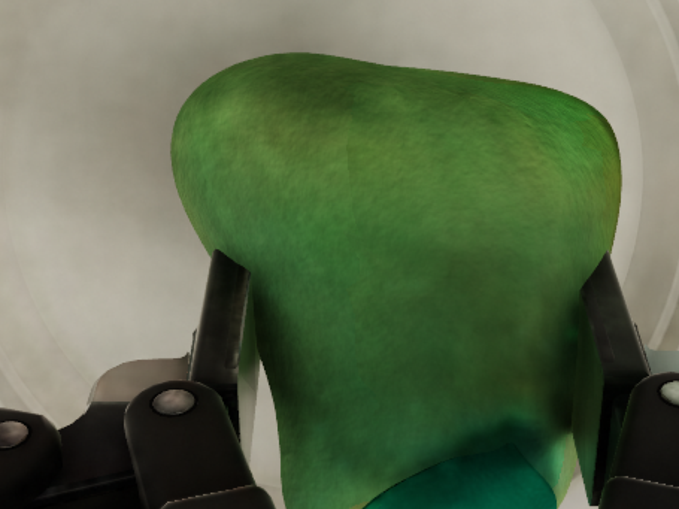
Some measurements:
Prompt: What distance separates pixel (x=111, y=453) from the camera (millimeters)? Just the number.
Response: 156

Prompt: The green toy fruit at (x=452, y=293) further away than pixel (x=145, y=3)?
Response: no

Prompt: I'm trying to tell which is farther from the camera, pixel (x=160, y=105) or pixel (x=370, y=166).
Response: pixel (x=160, y=105)

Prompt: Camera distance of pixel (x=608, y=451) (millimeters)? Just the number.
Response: 169

